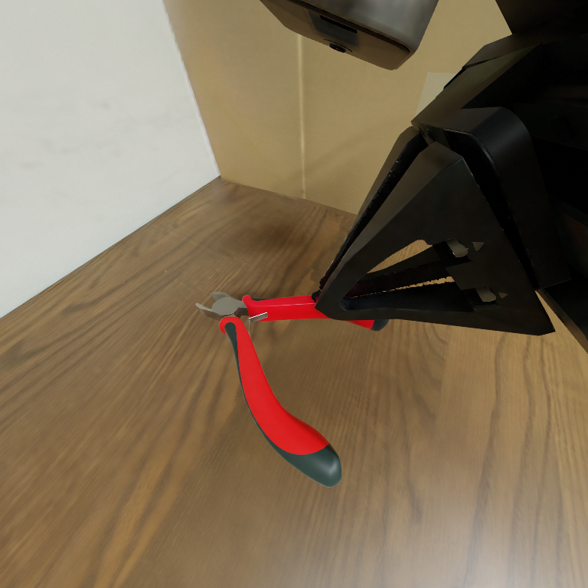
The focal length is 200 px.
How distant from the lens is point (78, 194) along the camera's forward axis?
0.977 ft

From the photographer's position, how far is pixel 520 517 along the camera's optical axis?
0.160 meters

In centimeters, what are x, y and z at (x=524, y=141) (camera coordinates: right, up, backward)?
(4.1, 2.7, -3.6)

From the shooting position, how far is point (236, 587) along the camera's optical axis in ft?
0.475

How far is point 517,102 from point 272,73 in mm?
390

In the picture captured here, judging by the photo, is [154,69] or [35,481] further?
[154,69]

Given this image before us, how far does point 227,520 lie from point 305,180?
1.560ft

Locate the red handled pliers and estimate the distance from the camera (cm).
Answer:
[274,421], 7.2 cm

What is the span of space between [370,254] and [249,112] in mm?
422

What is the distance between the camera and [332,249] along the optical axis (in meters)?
0.337

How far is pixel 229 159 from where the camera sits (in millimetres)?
433

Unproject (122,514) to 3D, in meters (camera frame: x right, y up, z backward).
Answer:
(-0.142, -0.182, -0.167)

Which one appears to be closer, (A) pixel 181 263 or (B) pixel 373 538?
(B) pixel 373 538

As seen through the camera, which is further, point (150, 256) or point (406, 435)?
point (150, 256)

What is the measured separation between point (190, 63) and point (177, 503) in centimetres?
58.3

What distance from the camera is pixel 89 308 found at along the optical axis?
0.284m

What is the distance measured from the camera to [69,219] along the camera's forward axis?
0.300 m

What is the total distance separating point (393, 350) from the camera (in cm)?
23.9
